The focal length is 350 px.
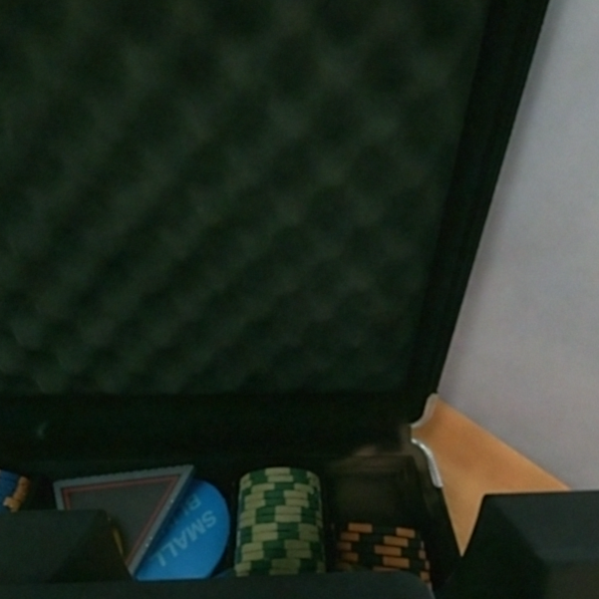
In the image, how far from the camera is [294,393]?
7.72 inches

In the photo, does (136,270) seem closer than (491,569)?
No

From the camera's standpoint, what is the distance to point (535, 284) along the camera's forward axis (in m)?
0.165

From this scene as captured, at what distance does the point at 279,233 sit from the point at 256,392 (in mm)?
90

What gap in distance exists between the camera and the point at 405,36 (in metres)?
0.122

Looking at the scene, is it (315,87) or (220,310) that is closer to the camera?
(315,87)

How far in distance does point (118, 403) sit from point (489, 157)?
203mm

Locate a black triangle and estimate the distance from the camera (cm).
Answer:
(156,494), 16.3 cm

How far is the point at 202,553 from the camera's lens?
6.12 inches

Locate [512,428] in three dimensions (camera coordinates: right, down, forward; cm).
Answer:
(13.0, 8.1, 21.6)

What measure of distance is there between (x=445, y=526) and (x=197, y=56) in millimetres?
208

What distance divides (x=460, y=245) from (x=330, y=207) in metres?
0.054

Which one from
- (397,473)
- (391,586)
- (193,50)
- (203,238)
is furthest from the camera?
(397,473)

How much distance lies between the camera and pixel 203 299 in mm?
163

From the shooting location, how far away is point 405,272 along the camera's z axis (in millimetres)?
165

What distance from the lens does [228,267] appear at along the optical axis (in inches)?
6.14

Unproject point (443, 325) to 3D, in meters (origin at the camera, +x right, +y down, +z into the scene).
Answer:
(0.063, 0.012, 0.155)

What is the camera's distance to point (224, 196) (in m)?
0.142
